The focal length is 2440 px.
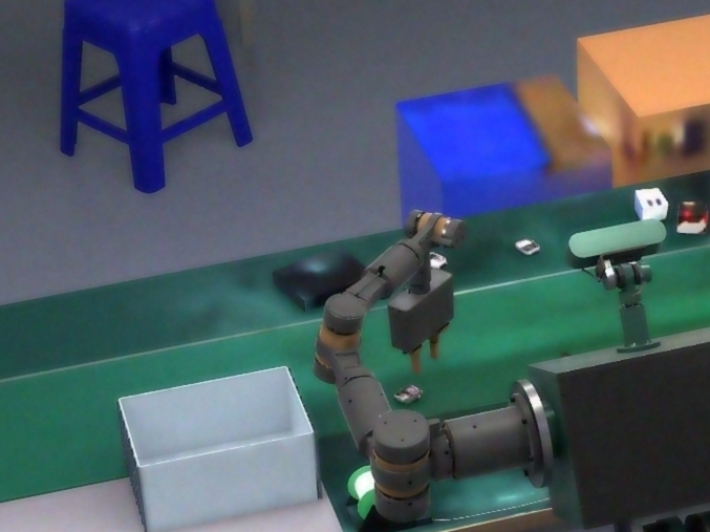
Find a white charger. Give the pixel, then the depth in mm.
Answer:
(651, 206), 4845 mm

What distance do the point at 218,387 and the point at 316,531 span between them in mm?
331

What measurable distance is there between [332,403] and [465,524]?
1.420ft

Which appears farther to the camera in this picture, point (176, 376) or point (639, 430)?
point (176, 376)

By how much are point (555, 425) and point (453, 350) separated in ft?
2.824

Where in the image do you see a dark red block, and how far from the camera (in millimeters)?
[690,219], 4802 millimeters

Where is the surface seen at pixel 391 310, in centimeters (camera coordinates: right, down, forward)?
(6.3, 7.6, 421.6)

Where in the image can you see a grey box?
[200, 462]

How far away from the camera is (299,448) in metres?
4.107

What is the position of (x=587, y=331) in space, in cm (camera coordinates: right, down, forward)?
(43.5, 12.1, 455.8)

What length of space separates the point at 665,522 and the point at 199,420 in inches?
36.54

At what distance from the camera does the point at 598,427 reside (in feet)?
11.973

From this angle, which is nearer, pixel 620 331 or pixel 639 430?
pixel 639 430

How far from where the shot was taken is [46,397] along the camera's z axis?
4.485 meters

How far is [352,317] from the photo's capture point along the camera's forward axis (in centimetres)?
391.4

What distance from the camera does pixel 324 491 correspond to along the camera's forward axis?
4190 mm

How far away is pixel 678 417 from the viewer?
12.050ft

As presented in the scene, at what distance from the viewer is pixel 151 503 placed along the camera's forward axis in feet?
13.416

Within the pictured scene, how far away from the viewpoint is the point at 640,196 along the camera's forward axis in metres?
4.872

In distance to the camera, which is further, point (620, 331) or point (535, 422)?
point (620, 331)
